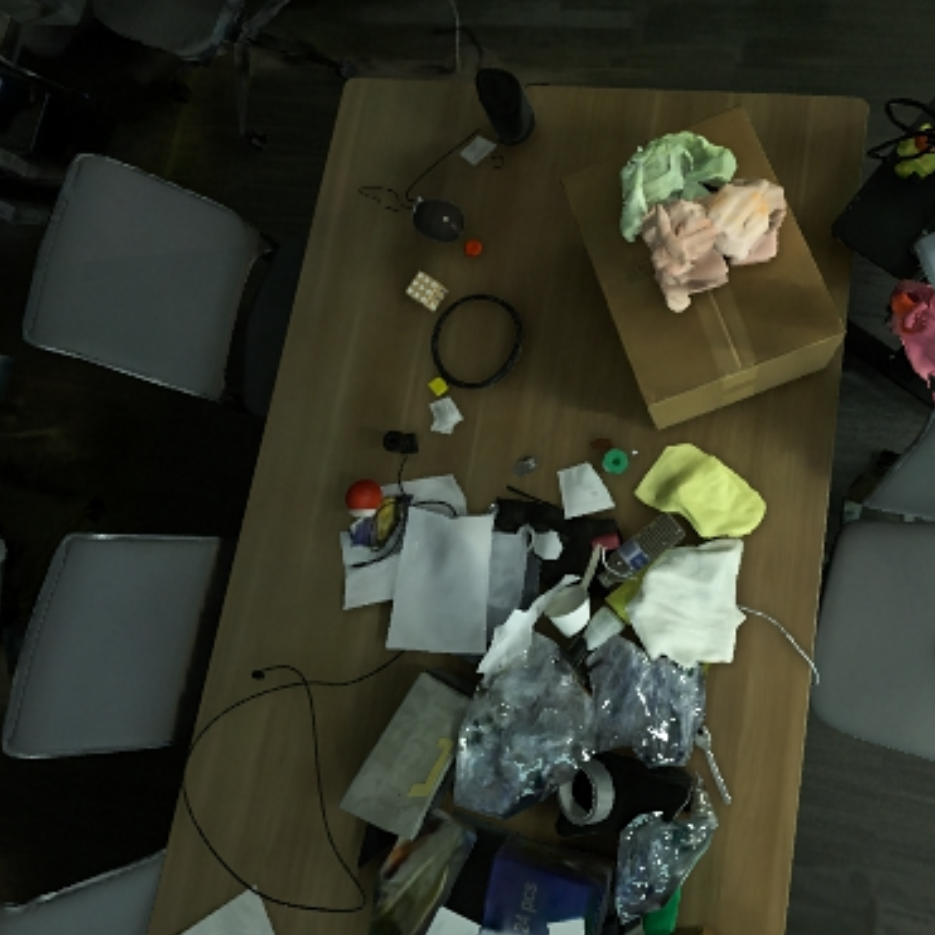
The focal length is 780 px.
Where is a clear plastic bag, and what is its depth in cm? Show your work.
Location: (653, 694)
Opposite edges: (592, 690), (702, 721)
Apparent span = sqrt((702 - 592)^2 + (721 - 690)^2) = 114 px
Actual span: about 21.3 cm
Depth = focal length * actual span / apparent span = 780 * 21.3 / 114 = 145.7 cm
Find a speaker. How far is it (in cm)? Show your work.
Location: (495, 89)
Opposite edges: (487, 68), (524, 140)
Apparent span = sqrt((524 - 487)^2 + (140 - 68)^2) = 81 px
Actual span: about 17.9 cm
Depth = focal length * actual span / apparent span = 780 * 17.9 / 81 = 172.4 cm
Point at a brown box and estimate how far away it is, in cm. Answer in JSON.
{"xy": [785, 313], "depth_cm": 131.0}
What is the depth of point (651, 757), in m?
1.344
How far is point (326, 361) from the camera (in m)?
1.747
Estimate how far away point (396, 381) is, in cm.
170.4
